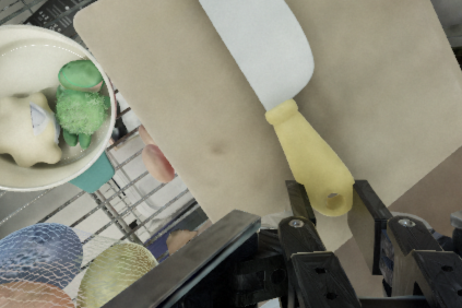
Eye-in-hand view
[request] How much do the fingers need to go left or right to get in line with the cream toy located at 27,142?
[reply] left by 21.8cm
[request] How much do the fingers need to go left or right to get in line with the green toy located at 92,108?
[reply] left by 17.1cm
[request] Along the direction of approach, how far does the green toy located at 92,108 lie ahead of the tips?
[reply] approximately 16.2cm
[request] remaining end effector advance to the cream toy located at 27,142?
[reply] approximately 14.0cm
